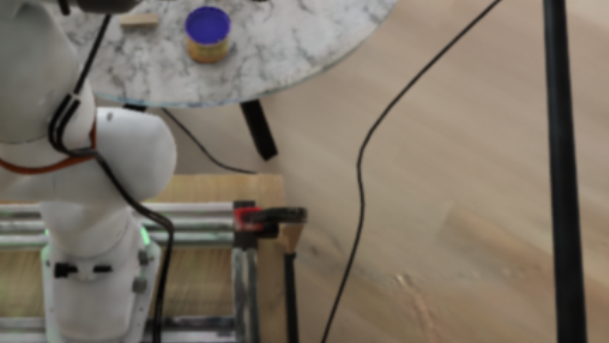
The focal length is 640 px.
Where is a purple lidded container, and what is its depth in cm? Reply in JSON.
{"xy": [216, 26], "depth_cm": 120.8}
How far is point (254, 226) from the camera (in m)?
1.044
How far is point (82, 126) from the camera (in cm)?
59.6
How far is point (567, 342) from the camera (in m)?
0.511
